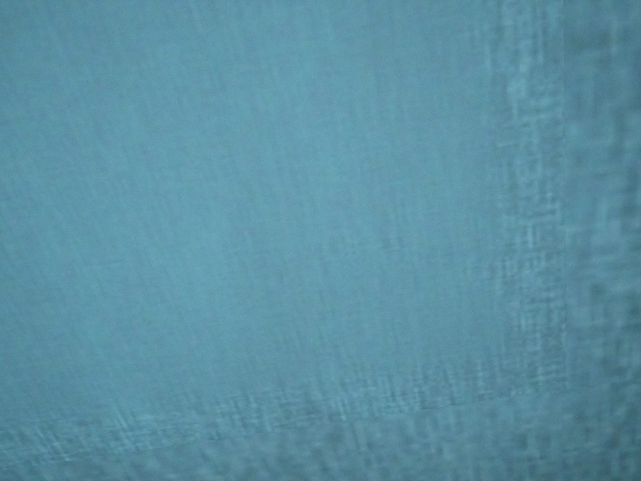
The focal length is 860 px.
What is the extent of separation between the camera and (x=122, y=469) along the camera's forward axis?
51.1 centimetres

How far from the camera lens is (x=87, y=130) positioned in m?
0.359

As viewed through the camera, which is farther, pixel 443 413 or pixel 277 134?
pixel 443 413

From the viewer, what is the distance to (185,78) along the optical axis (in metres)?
0.345

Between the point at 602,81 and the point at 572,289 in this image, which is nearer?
the point at 602,81

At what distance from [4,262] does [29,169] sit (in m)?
0.058

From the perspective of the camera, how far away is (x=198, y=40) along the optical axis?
0.334 meters

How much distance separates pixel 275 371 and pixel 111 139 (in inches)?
6.32

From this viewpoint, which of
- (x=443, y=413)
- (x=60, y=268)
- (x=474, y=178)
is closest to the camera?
(x=474, y=178)

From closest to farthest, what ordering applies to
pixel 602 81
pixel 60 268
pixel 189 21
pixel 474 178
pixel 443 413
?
pixel 189 21 → pixel 602 81 → pixel 474 178 → pixel 60 268 → pixel 443 413

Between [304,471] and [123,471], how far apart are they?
0.350ft

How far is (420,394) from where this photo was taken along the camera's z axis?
0.474m

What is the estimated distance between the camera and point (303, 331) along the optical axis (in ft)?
1.444

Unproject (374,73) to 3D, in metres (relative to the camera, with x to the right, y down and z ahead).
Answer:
(0.022, -0.067, 0.346)

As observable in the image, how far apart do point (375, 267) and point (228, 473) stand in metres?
0.182

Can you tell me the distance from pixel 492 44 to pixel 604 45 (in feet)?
0.146

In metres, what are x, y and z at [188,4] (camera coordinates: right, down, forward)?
(-0.050, -0.089, 0.325)

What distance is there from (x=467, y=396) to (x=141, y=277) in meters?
0.191

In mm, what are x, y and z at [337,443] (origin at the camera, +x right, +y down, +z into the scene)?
(10, 117, 500)

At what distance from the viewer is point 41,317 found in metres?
0.428

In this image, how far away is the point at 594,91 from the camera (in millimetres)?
354

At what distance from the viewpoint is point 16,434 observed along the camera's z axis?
0.487 metres

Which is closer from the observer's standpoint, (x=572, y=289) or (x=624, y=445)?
(x=572, y=289)
